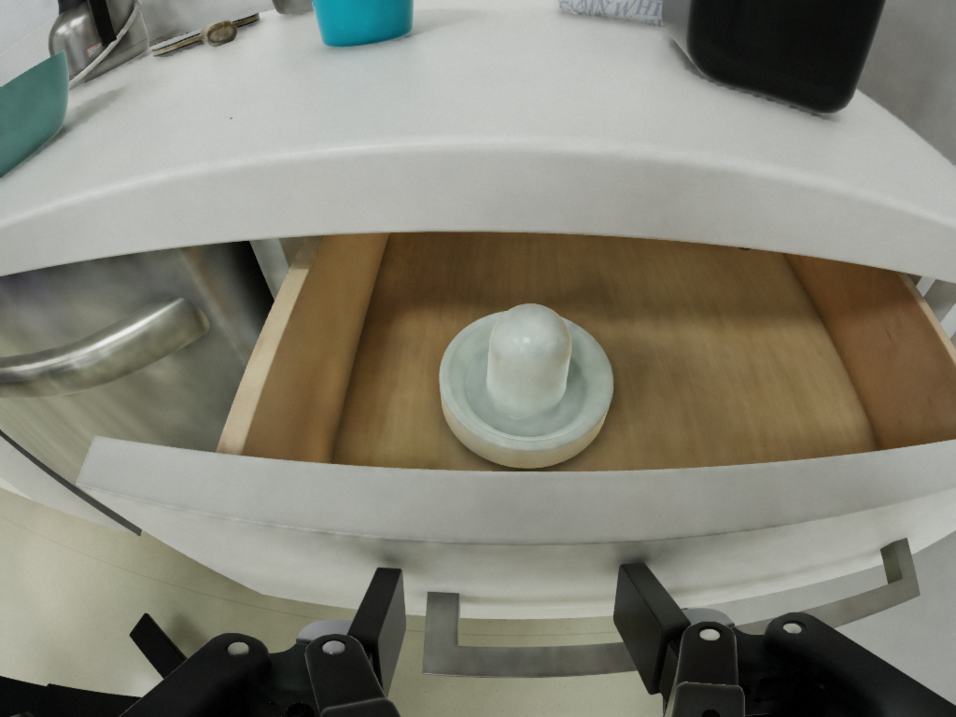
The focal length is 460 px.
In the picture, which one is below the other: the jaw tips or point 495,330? the jaw tips
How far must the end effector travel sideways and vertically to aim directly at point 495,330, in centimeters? left by 0.1 and up by 8.1
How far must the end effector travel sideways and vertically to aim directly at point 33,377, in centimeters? left by 27.4 and up by 5.6
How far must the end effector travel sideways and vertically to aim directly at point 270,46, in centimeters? left by 17.9 and up by 32.0
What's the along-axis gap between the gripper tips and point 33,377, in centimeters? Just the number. 5.9
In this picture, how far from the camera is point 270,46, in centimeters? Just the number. 29.0
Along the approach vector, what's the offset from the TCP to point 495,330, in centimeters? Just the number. 10.9
